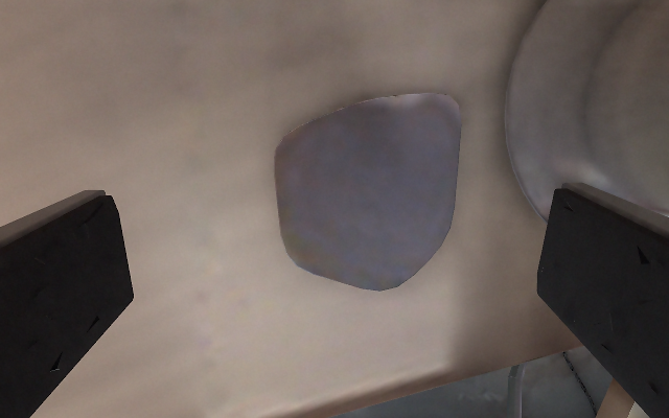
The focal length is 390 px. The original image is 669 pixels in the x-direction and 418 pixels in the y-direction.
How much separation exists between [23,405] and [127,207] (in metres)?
0.109

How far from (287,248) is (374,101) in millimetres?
64

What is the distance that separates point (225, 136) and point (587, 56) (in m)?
0.126

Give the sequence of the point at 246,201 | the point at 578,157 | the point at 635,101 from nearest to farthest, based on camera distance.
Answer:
1. the point at 635,101
2. the point at 578,157
3. the point at 246,201

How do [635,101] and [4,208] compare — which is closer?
[635,101]

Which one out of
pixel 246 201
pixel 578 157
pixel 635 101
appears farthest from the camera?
pixel 246 201

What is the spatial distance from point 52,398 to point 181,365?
0.189ft

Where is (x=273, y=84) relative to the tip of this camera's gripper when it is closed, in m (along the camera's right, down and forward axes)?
(-0.022, -0.054, 0.063)

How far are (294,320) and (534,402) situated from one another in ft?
2.657

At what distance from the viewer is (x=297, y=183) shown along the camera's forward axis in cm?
14.7

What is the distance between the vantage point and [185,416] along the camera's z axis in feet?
0.538

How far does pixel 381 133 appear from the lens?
0.144 meters

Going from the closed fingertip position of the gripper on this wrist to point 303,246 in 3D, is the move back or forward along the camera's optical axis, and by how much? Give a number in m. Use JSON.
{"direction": "forward", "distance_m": 0.069}

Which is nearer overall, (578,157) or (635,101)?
(635,101)

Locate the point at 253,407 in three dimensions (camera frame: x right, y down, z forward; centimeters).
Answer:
(-3.4, 8.2, 16.3)

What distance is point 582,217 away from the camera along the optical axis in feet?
0.223

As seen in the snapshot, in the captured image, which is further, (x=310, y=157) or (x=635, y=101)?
(x=310, y=157)

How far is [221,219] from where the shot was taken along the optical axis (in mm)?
152

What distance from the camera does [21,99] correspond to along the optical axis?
0.484ft

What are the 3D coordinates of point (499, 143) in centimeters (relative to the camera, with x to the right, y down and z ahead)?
(6.1, -2.4, 14.6)

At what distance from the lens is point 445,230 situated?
14.8 centimetres

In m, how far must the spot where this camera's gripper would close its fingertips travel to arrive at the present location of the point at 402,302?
0.084

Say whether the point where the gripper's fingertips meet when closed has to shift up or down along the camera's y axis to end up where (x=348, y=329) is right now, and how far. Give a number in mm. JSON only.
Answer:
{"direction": "down", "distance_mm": 41}

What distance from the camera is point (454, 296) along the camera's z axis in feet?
0.506

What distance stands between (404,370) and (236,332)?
7.0 centimetres

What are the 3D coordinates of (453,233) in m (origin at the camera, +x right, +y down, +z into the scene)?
(0.046, 0.009, 0.151)

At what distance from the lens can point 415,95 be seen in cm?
14.1
